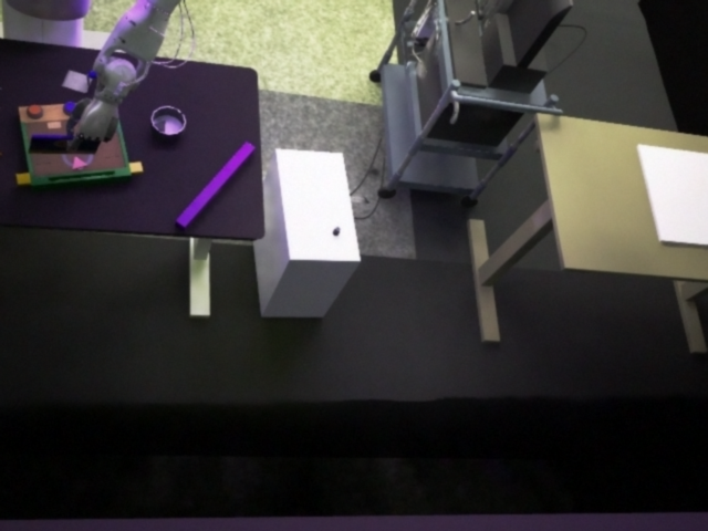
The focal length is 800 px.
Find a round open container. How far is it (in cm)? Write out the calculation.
Pixel: (172, 131)
Edges: (162, 141), (173, 107)
Apparent size = sqrt((173 - 162)^2 + (141 - 107)^2) = 36 px
True size ≈ 11.0 cm
Depth = focal length * true size / apparent size = 800 * 11.0 / 36 = 244.4 cm
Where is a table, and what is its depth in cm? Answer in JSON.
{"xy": [596, 214], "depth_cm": 268.2}
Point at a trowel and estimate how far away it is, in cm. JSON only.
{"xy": [83, 86], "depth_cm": 234.8}
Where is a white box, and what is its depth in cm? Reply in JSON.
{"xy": [300, 281], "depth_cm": 274.0}
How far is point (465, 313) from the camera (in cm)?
326.7
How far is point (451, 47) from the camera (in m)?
2.841
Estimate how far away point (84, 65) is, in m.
2.382
